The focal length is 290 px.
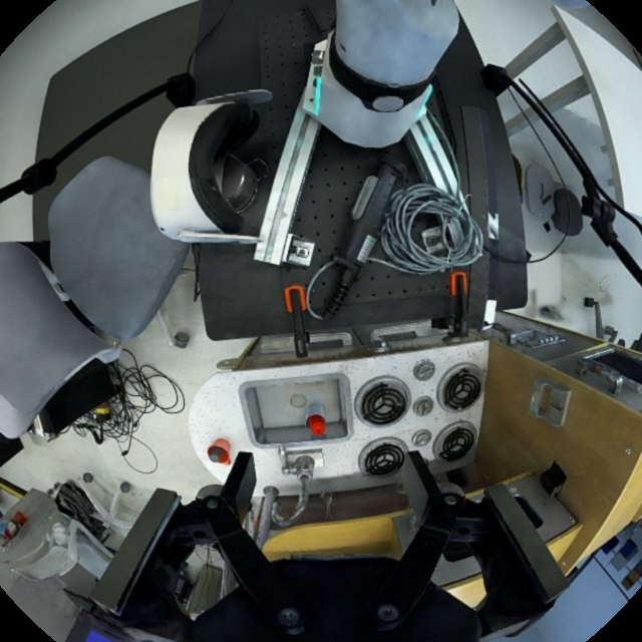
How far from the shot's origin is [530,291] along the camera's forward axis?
3.830ft

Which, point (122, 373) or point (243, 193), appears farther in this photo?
point (122, 373)

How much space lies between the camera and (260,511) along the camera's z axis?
0.63m

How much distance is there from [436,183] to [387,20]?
0.890ft

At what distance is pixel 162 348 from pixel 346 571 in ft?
4.36

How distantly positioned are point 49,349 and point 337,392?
71.6 cm

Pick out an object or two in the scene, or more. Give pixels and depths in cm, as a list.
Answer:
- shiny rounded container (233, 187): 35.6 cm
- coiled grey cable (436, 207): 37.1 cm
- enabling switch (390, 188): 36.4 cm
- sink basin (272, 417): 70.8 cm

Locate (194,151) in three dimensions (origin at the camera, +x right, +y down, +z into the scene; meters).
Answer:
(-0.135, -0.180, 0.248)

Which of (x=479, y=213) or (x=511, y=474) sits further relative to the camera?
(x=511, y=474)

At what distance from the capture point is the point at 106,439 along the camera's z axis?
1266 mm

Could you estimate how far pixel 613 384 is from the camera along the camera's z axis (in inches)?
10.71

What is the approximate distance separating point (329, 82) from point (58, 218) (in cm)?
90.7

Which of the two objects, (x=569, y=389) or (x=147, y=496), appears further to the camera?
(x=147, y=496)

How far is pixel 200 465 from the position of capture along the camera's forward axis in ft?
4.26

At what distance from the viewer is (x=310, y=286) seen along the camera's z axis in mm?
426

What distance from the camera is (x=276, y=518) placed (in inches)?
19.50

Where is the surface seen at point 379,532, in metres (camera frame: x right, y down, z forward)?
(0.109, 0.392, 0.424)

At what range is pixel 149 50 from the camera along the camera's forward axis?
84.9 cm
